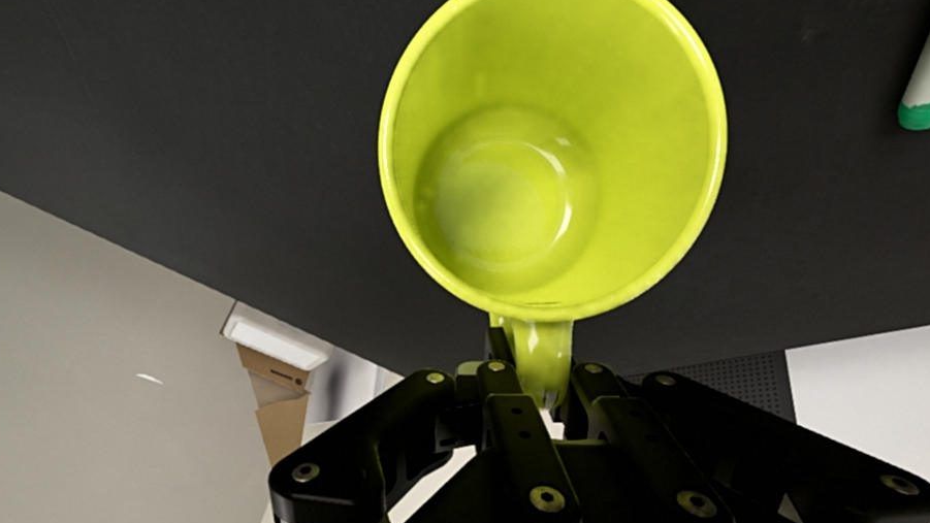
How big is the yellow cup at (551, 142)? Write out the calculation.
Actual size ≈ 8.6 cm
Edge pixels: (436, 281), (668, 2)
Apparent size = √((668 − 436)² + (281 − 2)²) = 363 px
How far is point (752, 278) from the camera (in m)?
0.296
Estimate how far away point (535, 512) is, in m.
0.070
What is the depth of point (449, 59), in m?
0.122
